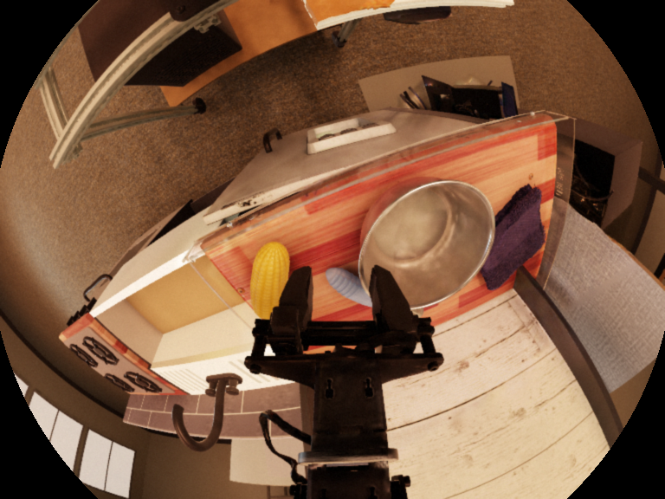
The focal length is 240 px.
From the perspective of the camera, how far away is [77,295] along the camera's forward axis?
839 mm

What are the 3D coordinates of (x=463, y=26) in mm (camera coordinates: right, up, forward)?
(414, 704, 419)

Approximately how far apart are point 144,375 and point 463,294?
0.601 m

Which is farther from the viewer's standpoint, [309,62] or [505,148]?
[309,62]

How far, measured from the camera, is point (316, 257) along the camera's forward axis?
0.690ft

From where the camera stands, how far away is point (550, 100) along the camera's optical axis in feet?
1.762

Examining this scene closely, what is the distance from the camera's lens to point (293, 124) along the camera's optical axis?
1.942ft

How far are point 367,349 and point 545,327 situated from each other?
0.293 metres

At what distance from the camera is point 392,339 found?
101 millimetres

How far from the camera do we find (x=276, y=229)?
0.190 m

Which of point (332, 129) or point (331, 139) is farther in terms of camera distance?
point (332, 129)

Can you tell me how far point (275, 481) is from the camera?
0.603 metres

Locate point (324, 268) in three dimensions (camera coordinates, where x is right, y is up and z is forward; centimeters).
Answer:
(-0.8, -1.7, 21.8)

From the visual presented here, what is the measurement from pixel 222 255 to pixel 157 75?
33.7 centimetres

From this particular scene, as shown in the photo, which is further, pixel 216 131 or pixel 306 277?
pixel 216 131

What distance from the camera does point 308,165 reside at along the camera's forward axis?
21.4 cm

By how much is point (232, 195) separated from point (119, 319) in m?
0.364
